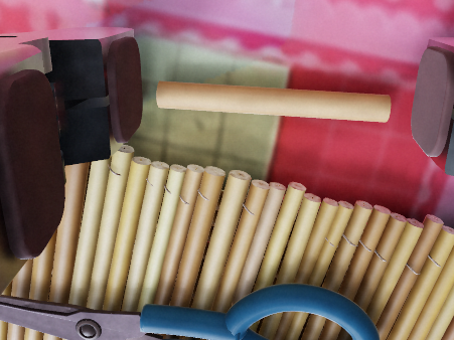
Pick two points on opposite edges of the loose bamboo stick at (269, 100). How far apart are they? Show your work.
Real span ≈ 8.2 cm
Edge pixels: (156, 94), (390, 108)
Span in the image = √((390 - 156)² + (108 - 94)²) = 234 px
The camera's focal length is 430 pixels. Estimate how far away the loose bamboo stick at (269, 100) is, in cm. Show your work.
Distance = focal length × real span / span in the image = 430 × 8.2 / 234 = 15.1 cm
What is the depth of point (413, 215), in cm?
17.3
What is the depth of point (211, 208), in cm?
16.2
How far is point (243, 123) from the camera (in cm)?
16.5
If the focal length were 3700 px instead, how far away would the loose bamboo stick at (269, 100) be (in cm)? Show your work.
Distance = focal length × real span / span in the image = 3700 × 8.2 / 234 = 129.7 cm
